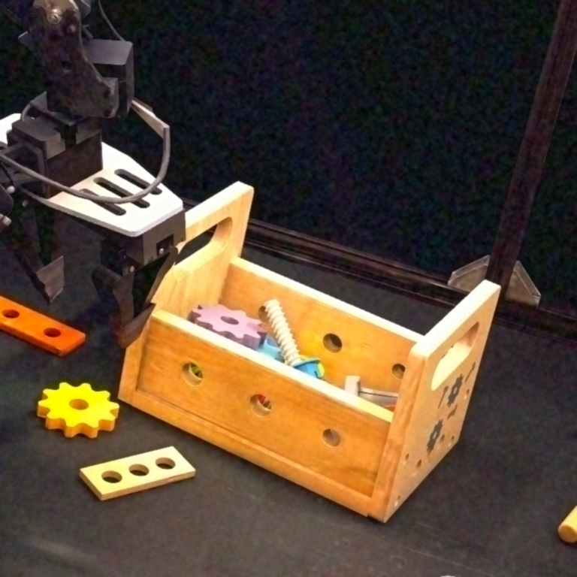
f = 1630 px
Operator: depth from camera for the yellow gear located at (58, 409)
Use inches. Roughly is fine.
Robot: 42
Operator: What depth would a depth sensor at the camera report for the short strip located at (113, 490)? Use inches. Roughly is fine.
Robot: 40
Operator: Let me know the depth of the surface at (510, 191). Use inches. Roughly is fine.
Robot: 50
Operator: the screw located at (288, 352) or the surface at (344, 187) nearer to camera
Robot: screw located at (288, 352)
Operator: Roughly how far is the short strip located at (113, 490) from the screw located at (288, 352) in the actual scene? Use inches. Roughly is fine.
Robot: 6
